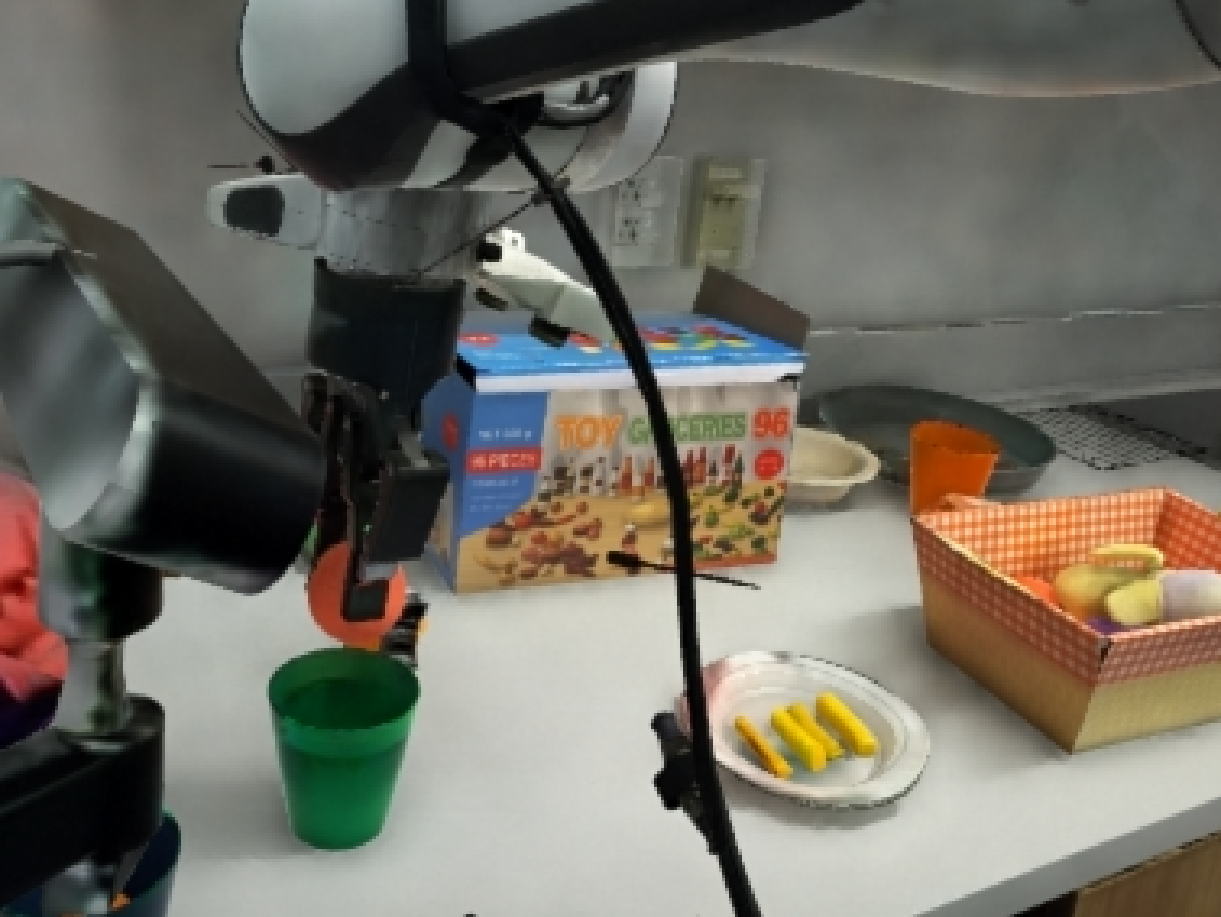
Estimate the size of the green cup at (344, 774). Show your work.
True span ≈ 10.2 cm
Endpoints: (344, 648), (344, 848)
Span in the image = 848 - 648 = 200 px
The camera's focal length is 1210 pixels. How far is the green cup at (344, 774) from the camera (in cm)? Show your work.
Depth = focal length * true span / span in the image = 1210 * 10.2 / 200 = 61.7 cm
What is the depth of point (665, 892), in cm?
62.9
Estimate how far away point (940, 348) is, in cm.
143.6
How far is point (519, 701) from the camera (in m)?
0.783
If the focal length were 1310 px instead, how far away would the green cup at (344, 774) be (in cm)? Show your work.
Depth = focal length * true span / span in the image = 1310 * 10.2 / 200 = 66.8 cm
